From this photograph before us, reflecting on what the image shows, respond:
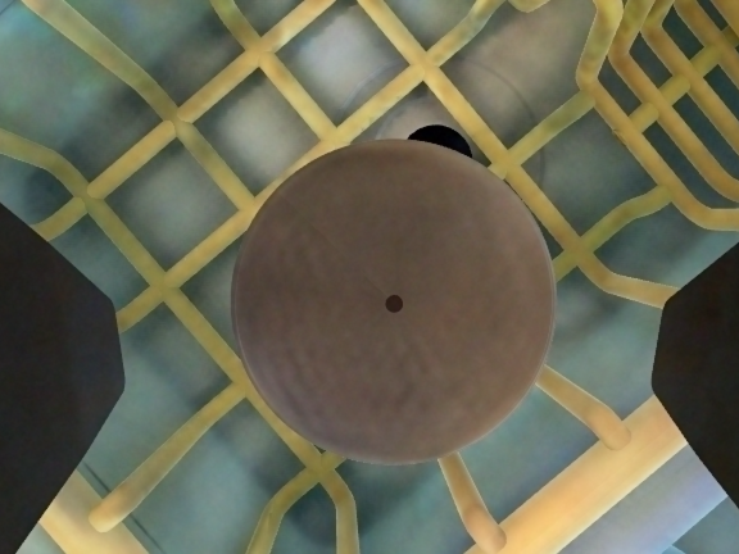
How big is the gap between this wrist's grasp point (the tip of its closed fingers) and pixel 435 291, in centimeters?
1.8

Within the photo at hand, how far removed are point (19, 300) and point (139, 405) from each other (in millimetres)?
89

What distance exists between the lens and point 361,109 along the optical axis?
0.159 metres

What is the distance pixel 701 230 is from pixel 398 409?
100 millimetres

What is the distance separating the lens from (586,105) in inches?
5.80

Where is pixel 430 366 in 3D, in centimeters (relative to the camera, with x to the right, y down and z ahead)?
(0.9, 1.3, 10.2)

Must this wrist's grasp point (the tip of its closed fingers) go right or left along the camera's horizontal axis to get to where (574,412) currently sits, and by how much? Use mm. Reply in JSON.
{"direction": "right", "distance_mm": 31}

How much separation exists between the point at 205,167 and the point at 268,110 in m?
0.020

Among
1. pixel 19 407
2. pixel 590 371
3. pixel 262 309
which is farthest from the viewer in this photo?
pixel 590 371

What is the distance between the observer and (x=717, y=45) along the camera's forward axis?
146 millimetres

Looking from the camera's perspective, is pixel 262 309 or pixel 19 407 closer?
pixel 19 407

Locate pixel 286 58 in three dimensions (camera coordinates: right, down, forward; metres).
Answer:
(-0.019, -0.050, 0.166)

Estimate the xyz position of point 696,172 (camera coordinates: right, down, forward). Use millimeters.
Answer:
(75, -24, 167)

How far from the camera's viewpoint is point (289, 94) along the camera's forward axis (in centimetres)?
15.8

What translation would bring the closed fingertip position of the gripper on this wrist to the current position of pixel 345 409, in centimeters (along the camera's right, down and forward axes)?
(-0.6, 1.1, 1.6)

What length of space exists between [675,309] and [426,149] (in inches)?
1.57

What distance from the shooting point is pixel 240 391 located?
16.0 centimetres

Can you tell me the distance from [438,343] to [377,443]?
0.017 m

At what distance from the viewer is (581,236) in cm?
16.1

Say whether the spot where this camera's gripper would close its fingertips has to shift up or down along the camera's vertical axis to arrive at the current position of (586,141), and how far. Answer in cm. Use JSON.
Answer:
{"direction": "up", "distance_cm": 3.9}

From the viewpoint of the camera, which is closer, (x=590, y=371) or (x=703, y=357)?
(x=703, y=357)

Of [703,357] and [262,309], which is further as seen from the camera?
[262,309]

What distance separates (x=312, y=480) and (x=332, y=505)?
0.012 metres

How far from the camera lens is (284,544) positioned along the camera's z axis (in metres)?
0.155

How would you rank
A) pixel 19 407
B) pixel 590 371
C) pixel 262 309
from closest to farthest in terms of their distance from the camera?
1. pixel 19 407
2. pixel 262 309
3. pixel 590 371

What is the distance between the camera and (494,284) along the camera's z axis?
102mm

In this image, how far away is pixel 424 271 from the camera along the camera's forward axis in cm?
10.2
